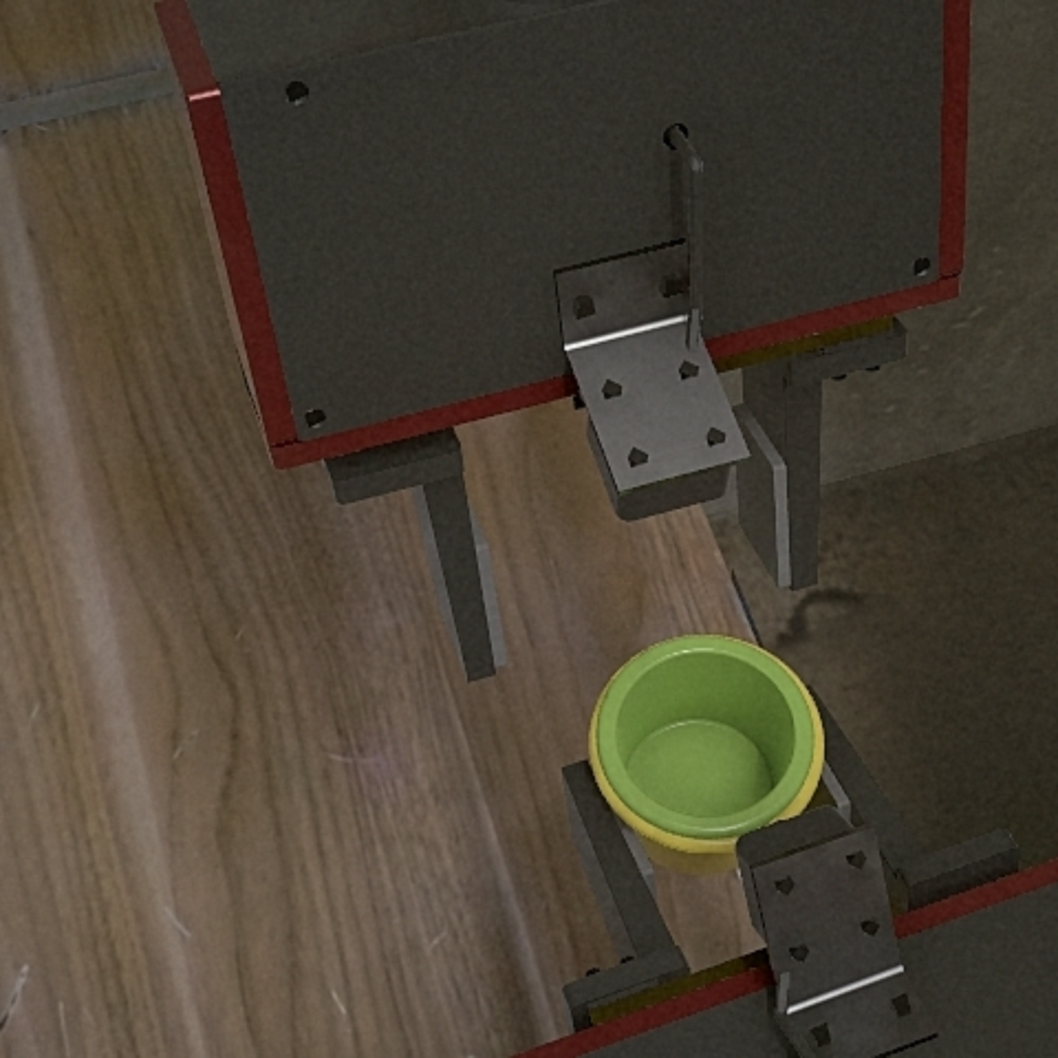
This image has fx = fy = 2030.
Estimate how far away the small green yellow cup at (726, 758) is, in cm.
48.4
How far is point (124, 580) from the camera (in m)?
0.717
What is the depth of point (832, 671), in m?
1.675
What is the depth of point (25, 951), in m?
0.647
